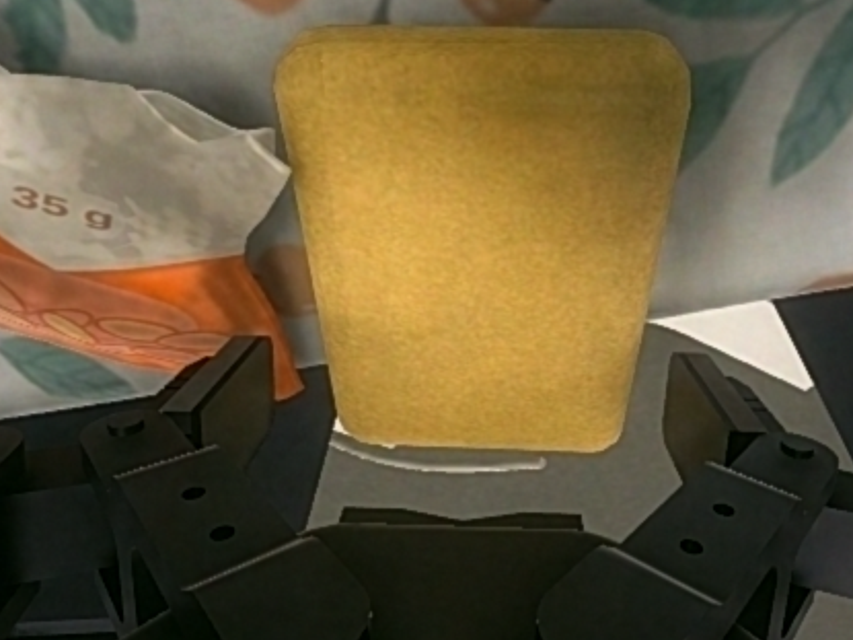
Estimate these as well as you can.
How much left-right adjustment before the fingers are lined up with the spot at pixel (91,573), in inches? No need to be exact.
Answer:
left by 6 in
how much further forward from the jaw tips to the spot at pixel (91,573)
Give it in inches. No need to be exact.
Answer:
around 4 in
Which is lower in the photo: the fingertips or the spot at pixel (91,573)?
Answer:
the spot at pixel (91,573)
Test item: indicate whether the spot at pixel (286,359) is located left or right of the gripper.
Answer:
left
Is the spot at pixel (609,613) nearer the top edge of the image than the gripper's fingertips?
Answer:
no
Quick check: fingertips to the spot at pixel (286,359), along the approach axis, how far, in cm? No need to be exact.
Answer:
around 2 cm
